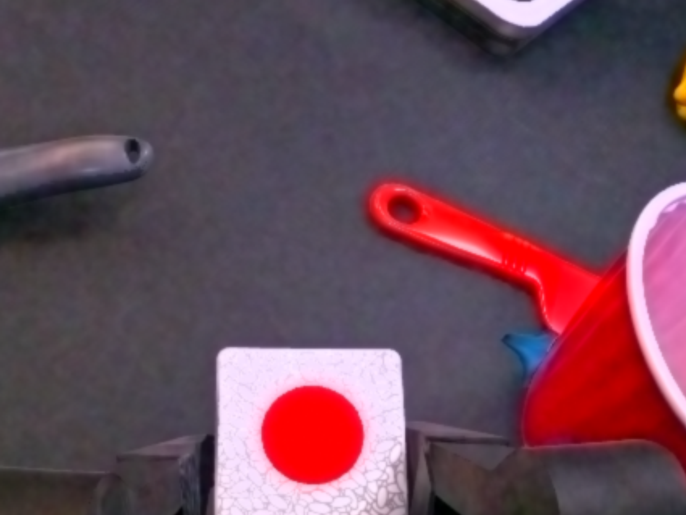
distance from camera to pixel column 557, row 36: 41.5cm
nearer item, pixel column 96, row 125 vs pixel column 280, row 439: Pixel column 280, row 439
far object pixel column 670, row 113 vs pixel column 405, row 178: Pixel column 670, row 113
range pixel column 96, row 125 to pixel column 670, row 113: 33.8cm
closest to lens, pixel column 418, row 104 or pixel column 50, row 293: Pixel column 50, row 293
